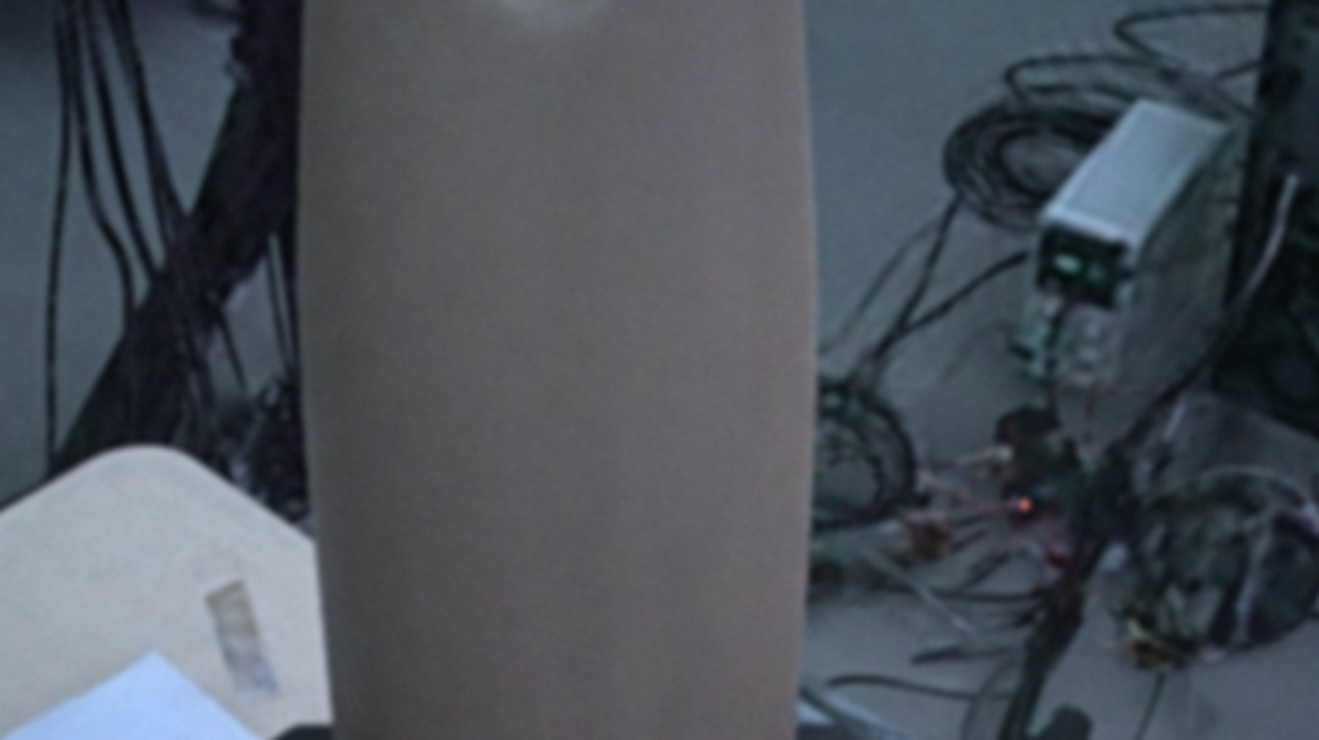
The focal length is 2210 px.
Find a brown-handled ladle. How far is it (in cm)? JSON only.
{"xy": [553, 374], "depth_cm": 9.6}
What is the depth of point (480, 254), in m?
0.094
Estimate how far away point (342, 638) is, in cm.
10.4
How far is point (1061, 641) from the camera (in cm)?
149.6
